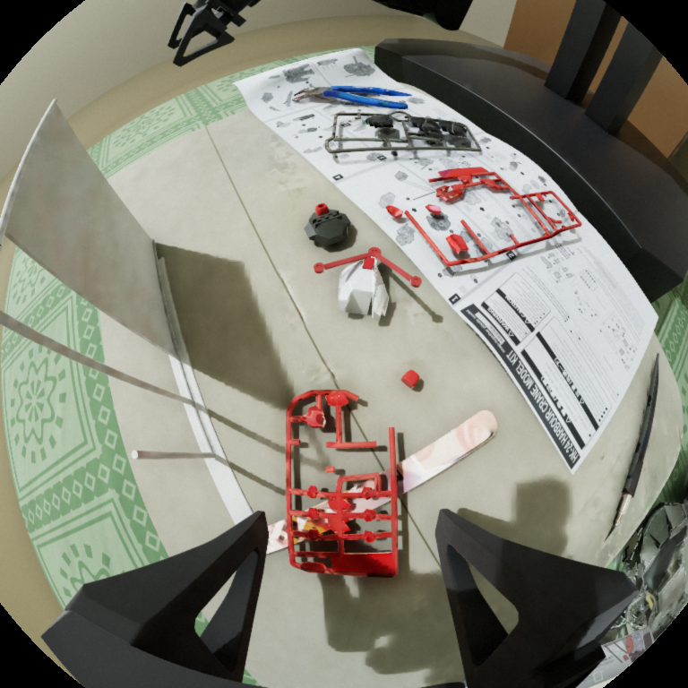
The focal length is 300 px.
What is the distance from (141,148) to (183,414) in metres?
0.936

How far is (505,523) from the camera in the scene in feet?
0.387

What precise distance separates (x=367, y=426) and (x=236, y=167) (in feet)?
0.719

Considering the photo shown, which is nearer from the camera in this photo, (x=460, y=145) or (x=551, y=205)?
(x=551, y=205)

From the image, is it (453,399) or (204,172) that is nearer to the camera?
(453,399)

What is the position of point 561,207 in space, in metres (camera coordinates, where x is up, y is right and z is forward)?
(0.117, 0.186, 0.187)

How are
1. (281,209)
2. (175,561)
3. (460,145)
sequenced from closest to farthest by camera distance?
1. (175,561)
2. (281,209)
3. (460,145)

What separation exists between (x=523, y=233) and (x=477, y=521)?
0.188 meters

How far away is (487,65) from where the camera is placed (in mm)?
304

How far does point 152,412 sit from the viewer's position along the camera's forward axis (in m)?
0.138

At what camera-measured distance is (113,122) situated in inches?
28.99

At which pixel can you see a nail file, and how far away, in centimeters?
(419, 465), 12.7 centimeters

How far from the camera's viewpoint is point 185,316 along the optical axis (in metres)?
0.157

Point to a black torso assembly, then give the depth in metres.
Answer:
[331,222], 0.161 metres

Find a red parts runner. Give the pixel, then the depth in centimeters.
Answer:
(343,564), 10.6 centimeters

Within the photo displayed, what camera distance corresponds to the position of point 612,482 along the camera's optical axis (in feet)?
0.391

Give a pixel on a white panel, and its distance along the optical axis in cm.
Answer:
(88, 244), 8.6 cm

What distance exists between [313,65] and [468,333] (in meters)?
0.330

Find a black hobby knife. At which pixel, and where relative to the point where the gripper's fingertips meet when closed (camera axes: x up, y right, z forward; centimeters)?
(630, 489), offset (-2.3, 17.8, 1.0)

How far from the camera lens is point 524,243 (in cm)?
16.1

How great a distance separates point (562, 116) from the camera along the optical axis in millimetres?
250

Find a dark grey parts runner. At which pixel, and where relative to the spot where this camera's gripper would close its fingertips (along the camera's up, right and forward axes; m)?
(455, 130), offset (0.251, 0.091, 0.096)

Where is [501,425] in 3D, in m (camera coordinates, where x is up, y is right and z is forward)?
(-0.043, 0.082, 0.136)
